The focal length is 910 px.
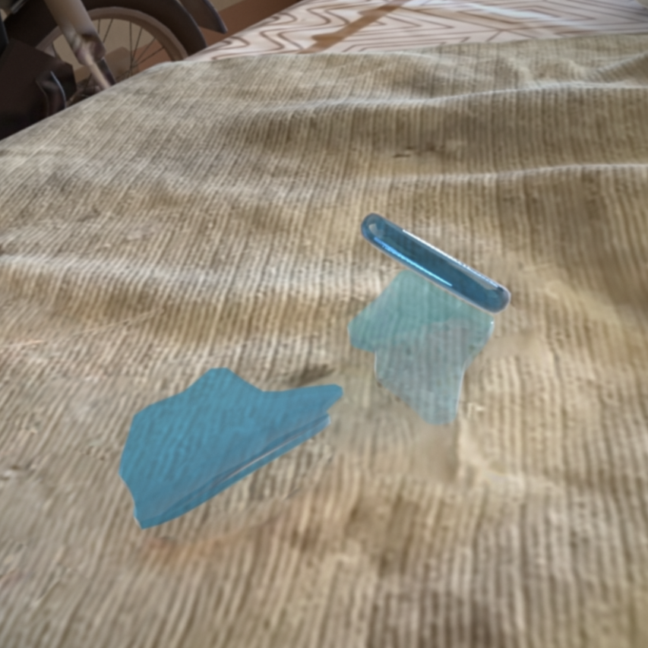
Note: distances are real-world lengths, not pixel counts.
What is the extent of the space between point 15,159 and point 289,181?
0.362ft

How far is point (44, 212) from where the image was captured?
29.4cm

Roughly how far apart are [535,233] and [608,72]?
119 mm

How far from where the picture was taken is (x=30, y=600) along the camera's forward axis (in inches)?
6.20

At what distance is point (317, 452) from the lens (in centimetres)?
18.2

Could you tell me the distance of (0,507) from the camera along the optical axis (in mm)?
179

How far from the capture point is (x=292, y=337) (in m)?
0.219

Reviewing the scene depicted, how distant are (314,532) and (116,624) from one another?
37mm

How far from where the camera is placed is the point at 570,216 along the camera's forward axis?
0.782 ft

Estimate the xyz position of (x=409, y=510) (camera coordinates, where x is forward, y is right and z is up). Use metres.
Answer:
(0.165, 0.016, -0.034)

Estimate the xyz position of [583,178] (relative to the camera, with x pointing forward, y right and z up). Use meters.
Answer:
(0.246, 0.070, 0.039)

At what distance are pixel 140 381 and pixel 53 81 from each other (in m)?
1.519

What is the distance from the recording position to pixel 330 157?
1.003ft

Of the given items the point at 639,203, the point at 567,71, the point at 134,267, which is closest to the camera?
the point at 639,203

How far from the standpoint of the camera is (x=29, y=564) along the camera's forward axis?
0.541 feet

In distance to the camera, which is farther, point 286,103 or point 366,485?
point 286,103

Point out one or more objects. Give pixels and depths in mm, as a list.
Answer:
- blue glass shard (203,447): 182 mm

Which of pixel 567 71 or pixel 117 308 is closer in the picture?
pixel 117 308
